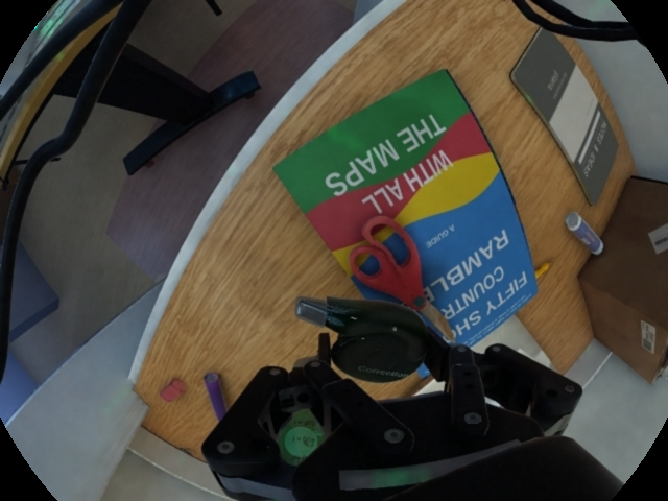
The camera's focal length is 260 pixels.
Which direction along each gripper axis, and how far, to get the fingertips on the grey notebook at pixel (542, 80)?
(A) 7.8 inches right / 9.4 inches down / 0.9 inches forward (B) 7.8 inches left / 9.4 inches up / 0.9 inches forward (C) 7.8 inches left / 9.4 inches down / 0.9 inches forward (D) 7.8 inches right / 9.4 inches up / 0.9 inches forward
D
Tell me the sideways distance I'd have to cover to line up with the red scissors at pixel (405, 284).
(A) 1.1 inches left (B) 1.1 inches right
B
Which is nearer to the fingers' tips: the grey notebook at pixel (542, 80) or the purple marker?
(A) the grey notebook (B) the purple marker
B
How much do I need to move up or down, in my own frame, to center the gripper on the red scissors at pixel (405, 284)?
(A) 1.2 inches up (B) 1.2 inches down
A
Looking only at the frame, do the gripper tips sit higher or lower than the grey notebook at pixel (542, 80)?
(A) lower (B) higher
A
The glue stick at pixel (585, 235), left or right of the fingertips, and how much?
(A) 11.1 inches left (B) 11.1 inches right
B
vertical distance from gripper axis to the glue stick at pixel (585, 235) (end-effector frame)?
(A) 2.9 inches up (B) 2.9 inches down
A
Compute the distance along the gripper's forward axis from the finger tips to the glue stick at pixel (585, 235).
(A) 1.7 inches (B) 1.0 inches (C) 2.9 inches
A
